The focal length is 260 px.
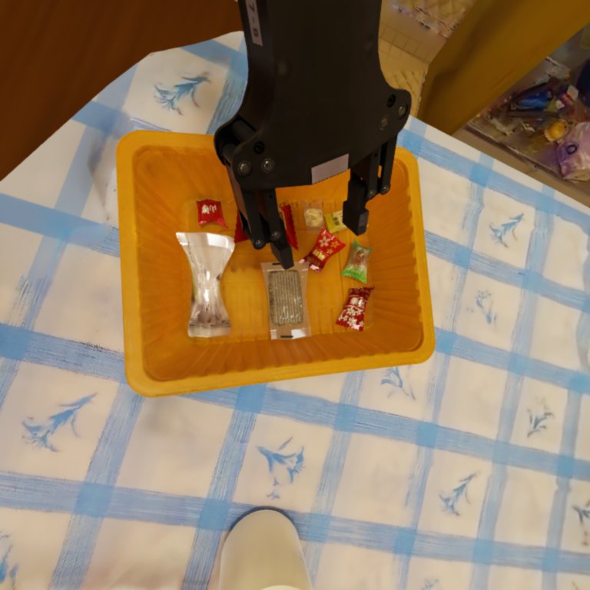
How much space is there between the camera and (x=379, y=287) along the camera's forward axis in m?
0.310

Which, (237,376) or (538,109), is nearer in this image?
(237,376)

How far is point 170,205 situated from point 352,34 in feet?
0.731

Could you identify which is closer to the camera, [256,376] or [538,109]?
[256,376]

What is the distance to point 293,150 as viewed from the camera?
0.365 feet

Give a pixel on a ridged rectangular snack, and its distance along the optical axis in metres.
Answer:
[296,312], 0.278 metres

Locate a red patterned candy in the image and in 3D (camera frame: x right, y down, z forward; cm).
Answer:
[350, 311], at (6.3, 1.9, 29.7)

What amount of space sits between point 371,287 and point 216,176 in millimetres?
203

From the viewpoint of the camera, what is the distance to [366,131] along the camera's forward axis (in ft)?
0.399

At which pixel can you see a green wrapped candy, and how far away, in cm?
(357, 261), 29.8 cm

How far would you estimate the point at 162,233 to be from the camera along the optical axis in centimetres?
24.6

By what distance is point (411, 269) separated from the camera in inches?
10.60

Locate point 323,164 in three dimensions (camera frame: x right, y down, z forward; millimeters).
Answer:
(13, -61, 122)

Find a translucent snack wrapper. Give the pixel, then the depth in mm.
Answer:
(213,249), 262 mm

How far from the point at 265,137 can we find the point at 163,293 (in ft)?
0.600

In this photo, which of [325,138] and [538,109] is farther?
[538,109]

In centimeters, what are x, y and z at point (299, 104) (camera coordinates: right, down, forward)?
(0.2, -7.2, 10.0)

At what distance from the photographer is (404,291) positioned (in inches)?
10.89

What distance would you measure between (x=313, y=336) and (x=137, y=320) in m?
0.172

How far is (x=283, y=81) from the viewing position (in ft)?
0.302

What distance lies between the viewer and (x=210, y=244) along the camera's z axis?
0.262m
